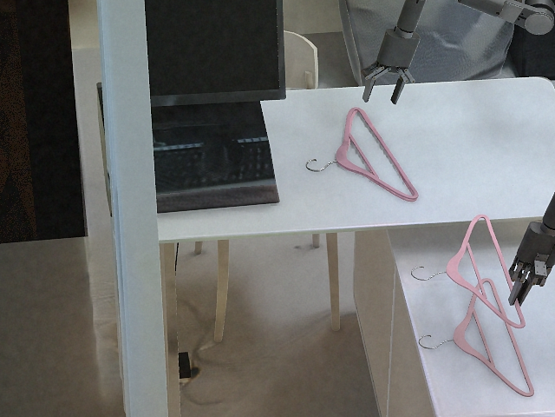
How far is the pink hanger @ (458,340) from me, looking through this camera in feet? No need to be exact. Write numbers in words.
fourteen feet
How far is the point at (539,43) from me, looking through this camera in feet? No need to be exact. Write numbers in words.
twenty feet
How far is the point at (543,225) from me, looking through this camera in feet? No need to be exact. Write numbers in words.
thirteen feet
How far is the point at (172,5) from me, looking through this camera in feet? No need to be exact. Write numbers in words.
fourteen feet
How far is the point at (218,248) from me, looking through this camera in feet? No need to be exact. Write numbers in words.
sixteen feet
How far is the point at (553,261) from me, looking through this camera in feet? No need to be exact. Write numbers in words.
thirteen feet
